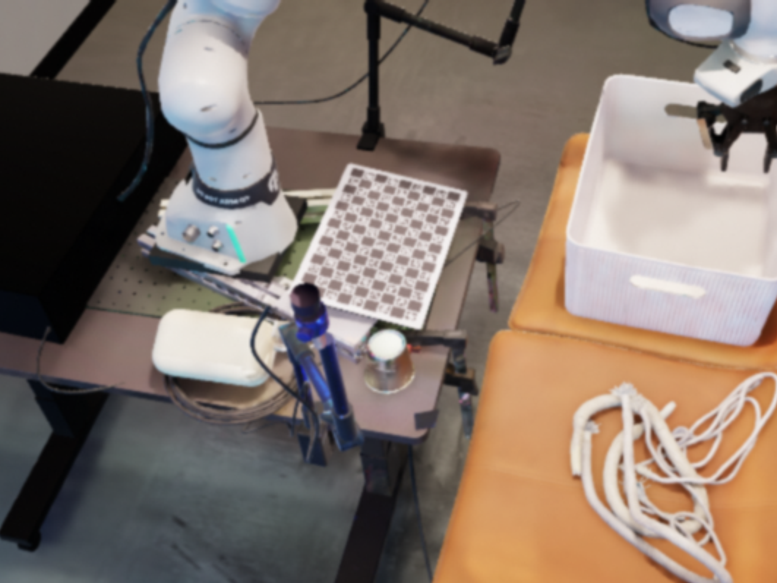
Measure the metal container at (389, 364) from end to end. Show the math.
Physical size ≈ 9.1 cm
Edges: (389, 329), (389, 394)
Size in pixels = 394 − 329 = 65 px
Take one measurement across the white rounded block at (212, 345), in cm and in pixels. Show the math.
Physical size ≈ 9.4 cm
Edges: (208, 380), (217, 313)
Size in pixels = √((217 − 208)² + (380 − 313)²) = 68 px
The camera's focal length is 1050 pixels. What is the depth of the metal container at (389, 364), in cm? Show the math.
Distance = focal length × physical size / size in pixels = 1050 × 9.1 / 65 = 147.0 cm
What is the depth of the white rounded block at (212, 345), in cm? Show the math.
Distance = focal length × physical size / size in pixels = 1050 × 9.4 / 68 = 145.1 cm
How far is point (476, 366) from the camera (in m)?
2.406
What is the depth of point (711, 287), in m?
1.388
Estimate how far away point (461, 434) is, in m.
2.289
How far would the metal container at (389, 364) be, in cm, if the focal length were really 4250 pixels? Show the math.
Distance = focal length × physical size / size in pixels = 4250 × 9.1 / 65 = 595.0 cm
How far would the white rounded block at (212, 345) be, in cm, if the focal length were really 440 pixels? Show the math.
Distance = focal length × physical size / size in pixels = 440 × 9.4 / 68 = 60.8 cm
